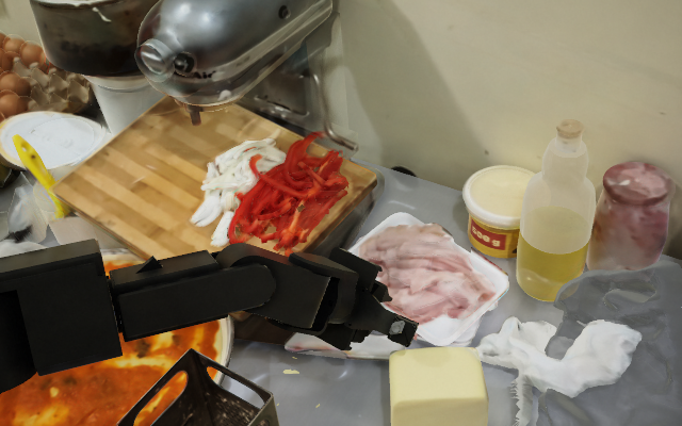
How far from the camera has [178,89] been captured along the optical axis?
2.921ft

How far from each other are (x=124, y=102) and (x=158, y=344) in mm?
375

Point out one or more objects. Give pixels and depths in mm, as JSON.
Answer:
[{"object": "mottled pink cylinder", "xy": [629, 196], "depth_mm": 945}, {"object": "crumpled white plastic bag", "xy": [603, 341], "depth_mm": 908}]

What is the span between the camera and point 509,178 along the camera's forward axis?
1.09 meters

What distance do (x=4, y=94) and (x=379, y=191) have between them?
2.035 feet

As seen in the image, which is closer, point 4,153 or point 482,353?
point 482,353

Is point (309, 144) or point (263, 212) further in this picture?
point (309, 144)

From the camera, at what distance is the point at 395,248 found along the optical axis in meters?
1.04

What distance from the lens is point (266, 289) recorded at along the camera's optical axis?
0.80m

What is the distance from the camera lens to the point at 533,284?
1.01m

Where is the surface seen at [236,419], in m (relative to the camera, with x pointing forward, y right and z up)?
(0.780, -0.100, -0.196)

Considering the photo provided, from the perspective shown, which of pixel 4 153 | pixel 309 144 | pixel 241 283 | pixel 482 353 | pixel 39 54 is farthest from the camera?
pixel 39 54

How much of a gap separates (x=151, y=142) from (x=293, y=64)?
22.5 cm

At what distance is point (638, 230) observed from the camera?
0.96 m

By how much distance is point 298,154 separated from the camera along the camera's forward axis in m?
1.01

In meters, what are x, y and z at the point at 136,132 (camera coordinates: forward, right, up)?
(1.112, -0.276, 0.109)

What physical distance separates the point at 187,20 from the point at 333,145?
0.842ft

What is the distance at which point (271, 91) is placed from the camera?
1.08 metres
